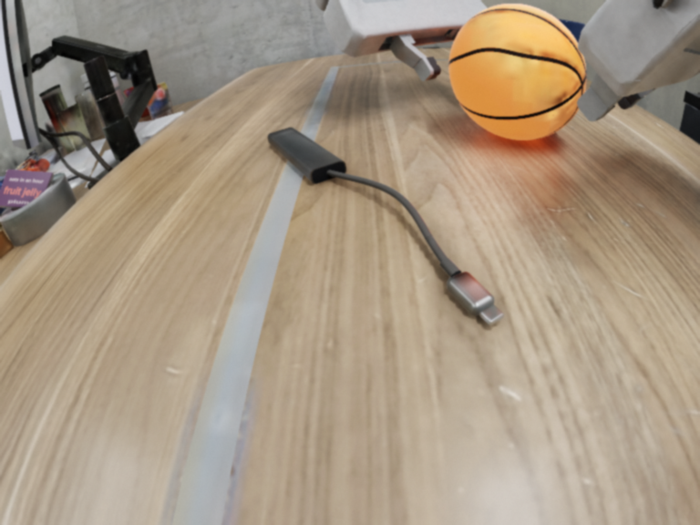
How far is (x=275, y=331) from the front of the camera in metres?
0.148

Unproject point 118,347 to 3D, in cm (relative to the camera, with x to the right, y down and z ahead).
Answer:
(-11.4, 4.2, 14.8)

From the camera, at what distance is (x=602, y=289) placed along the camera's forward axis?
0.140 meters

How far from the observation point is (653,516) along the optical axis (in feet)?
0.208

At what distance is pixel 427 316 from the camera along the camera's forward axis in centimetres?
14.5

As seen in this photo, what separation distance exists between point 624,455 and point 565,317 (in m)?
0.064

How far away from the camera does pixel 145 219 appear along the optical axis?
0.247 metres

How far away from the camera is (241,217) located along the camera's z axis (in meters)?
0.226

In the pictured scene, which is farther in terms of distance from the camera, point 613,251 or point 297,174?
point 297,174

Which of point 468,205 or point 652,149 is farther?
point 652,149

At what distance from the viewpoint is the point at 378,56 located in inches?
28.83

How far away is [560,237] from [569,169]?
9.6 cm

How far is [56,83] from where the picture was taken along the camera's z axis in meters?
0.855

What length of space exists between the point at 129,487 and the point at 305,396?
77 millimetres

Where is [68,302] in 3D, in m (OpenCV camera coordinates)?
(-0.180, 0.025, 0.180)

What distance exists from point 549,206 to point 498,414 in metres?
0.144

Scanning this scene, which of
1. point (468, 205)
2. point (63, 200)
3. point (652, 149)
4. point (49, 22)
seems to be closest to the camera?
point (468, 205)
